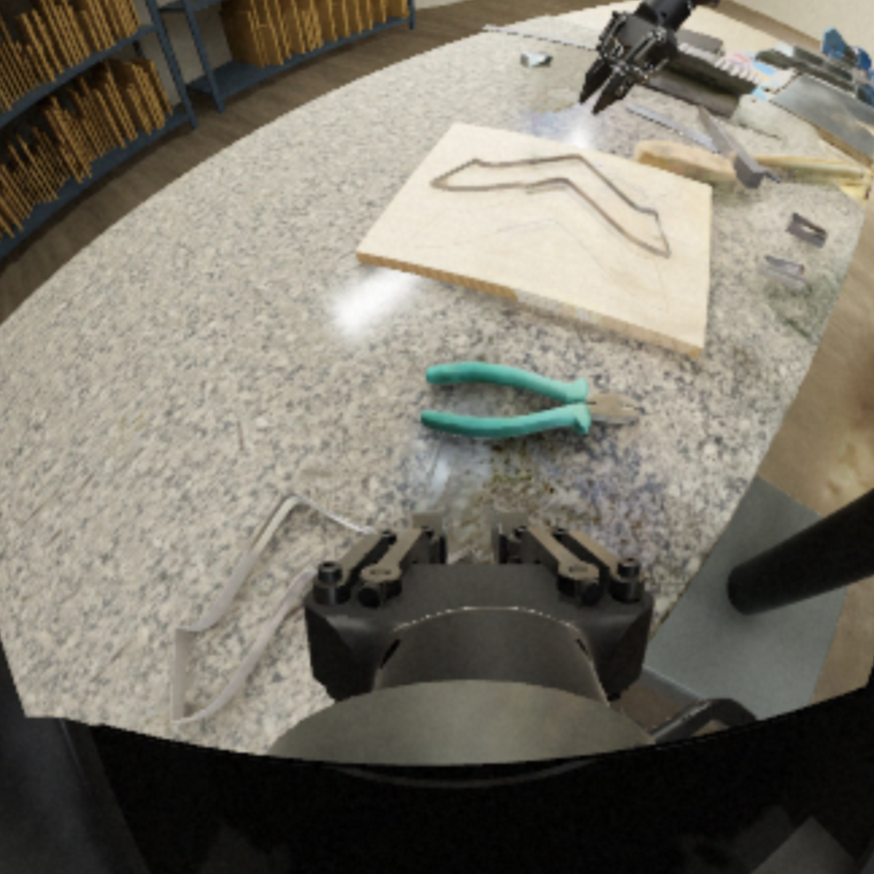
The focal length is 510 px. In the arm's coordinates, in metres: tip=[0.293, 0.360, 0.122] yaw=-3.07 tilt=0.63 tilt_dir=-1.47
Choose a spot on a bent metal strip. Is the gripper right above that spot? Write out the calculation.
Bent metal strip: pixel (173, 691)
Going straight down, the gripper lands at: (467, 561)
Error right in the image ~ -0.201 m
Error up in the image ~ -0.104 m
Image right, in the arm's axes = (cos(yaw), sin(yaw)) = (cos(-3.07), sin(-3.07)) = (-0.997, -0.072)
Image up, in the arm's axes = (-sin(yaw), cos(yaw)) = (0.072, -0.997)
Move = error right * image right + error up * image up = -0.201 * (-0.997, -0.072) + (-0.104) * (0.072, -0.997) = (0.193, 0.118) m
Target = tip + move = (0.293, 0.360) + (0.193, 0.118) = (0.486, 0.478) m
Distance to move = sqrt(0.193**2 + 0.118**2) = 0.226 m
Lined up (within 0.02 m)? 0.226 >= 0.02, so no
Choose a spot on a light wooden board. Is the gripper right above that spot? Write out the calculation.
Light wooden board: pixel (508, 241)
Going straight down, the gripper lands at: (467, 561)
Error right in the image ~ 0.044 m
Error up in the image ~ 0.292 m
Image right, in the arm's axes = (cos(yaw), sin(yaw)) = (cos(-3.07), sin(-3.07)) = (-0.997, -0.072)
Image up, in the arm's axes = (-sin(yaw), cos(yaw)) = (0.072, -0.997)
Move = error right * image right + error up * image up = 0.044 * (-0.997, -0.072) + 0.292 * (0.072, -0.997) = (-0.023, -0.294) m
Target = tip + move = (0.293, 0.360) + (-0.023, -0.294) = (0.270, 0.066) m
Distance to move = sqrt((-0.023)**2 + (-0.294)**2) = 0.295 m
Lined up (within 0.02 m)? 0.295 >= 0.02, so no
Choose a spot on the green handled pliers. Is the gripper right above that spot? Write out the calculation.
Green handled pliers: pixel (573, 414)
Going straight down, the gripper lands at: (467, 561)
Error right in the image ~ 0.079 m
Error up in the image ~ 0.103 m
Image right, in the arm's axes = (cos(yaw), sin(yaw)) = (cos(-3.07), sin(-3.07)) = (-0.997, -0.072)
Image up, in the arm's axes = (-sin(yaw), cos(yaw)) = (0.072, -0.997)
Move = error right * image right + error up * image up = 0.079 * (-0.997, -0.072) + 0.103 * (0.072, -0.997) = (-0.071, -0.108) m
Target = tip + move = (0.293, 0.360) + (-0.071, -0.108) = (0.222, 0.252) m
Distance to move = sqrt((-0.071)**2 + (-0.108)**2) = 0.129 m
Lined up (within 0.02 m)? 0.129 >= 0.02, so no
